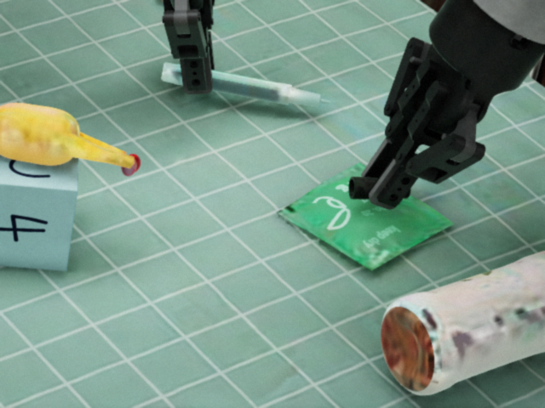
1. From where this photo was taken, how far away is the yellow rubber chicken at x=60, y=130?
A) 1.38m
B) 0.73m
A) 1.38m
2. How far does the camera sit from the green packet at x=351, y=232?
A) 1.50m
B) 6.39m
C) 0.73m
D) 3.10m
A) 1.50m
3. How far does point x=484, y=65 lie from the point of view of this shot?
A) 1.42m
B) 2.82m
A) 1.42m
